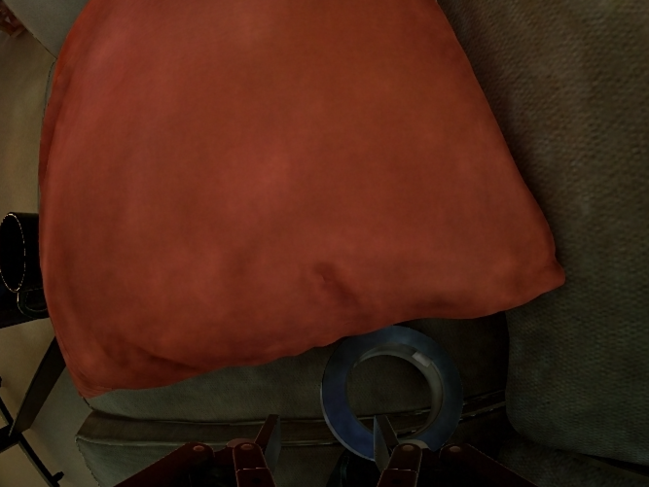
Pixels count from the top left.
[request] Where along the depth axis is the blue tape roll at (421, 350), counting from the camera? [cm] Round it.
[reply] 23 centimeters.
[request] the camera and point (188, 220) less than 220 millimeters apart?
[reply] Yes.
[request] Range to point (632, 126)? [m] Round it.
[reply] 0.08 meters.
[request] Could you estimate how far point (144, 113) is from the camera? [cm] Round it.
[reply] 12 centimeters.
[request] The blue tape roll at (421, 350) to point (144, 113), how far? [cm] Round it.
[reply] 24 centimeters.
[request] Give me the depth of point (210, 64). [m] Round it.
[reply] 0.11 meters.
